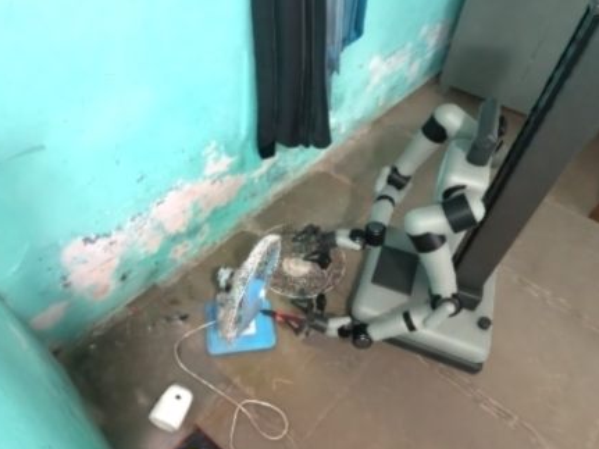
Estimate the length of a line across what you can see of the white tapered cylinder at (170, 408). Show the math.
True size ≈ 16.4 cm
Opposite edges: (161, 427), (182, 385)
Size in the image = √((182 - 161)² + (427 - 385)²) = 47 px
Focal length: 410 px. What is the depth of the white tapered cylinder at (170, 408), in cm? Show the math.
Depth = focal length × true size / size in the image = 410 × 16.4 / 47 = 143.1 cm
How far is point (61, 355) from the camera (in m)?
1.66
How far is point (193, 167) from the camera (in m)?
1.64
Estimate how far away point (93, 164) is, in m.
1.30
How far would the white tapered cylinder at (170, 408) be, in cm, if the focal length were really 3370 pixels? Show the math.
Depth = focal length × true size / size in the image = 3370 × 16.4 / 47 = 1175.9 cm
